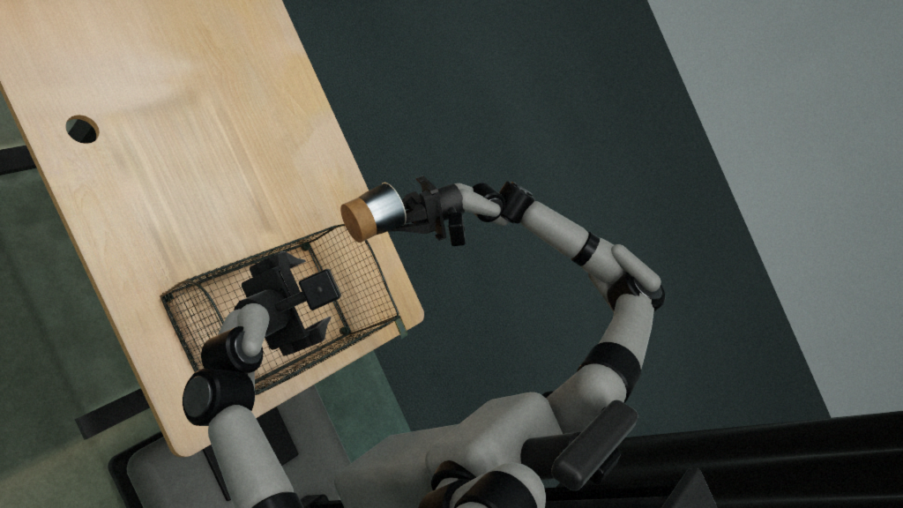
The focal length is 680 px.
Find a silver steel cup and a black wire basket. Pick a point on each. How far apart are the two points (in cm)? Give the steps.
Silver steel cup: at (390, 210), depth ≈ 110.3 cm
Black wire basket: at (166, 298), depth ≈ 109.3 cm
Difference in the image plane ≈ 38.6 cm
Depth difference = 110.3 − 109.3 = 1.0 cm
Straight-line distance = √(difference in the image plane² + depth difference²) = √(38.6² + 1.0²) = 38.6 cm
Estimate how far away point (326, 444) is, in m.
1.691
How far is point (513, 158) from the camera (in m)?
2.877
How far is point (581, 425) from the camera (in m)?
1.065
